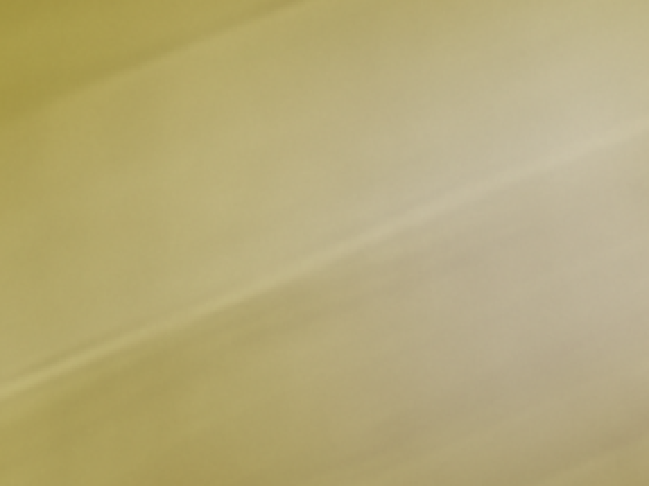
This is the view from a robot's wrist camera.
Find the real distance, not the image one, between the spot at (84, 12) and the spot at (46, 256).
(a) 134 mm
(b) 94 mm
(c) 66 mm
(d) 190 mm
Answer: (c) 66 mm
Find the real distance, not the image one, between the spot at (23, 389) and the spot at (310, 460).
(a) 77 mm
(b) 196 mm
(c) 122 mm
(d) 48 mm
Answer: (a) 77 mm
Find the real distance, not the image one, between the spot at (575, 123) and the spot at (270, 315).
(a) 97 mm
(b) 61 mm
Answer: (a) 97 mm
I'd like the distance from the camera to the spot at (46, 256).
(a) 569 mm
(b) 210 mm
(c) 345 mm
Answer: (c) 345 mm
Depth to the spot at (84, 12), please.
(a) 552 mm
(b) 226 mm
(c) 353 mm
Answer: (c) 353 mm
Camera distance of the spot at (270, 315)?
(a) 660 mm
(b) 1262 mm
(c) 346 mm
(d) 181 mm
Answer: (c) 346 mm
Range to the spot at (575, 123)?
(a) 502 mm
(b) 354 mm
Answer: (b) 354 mm
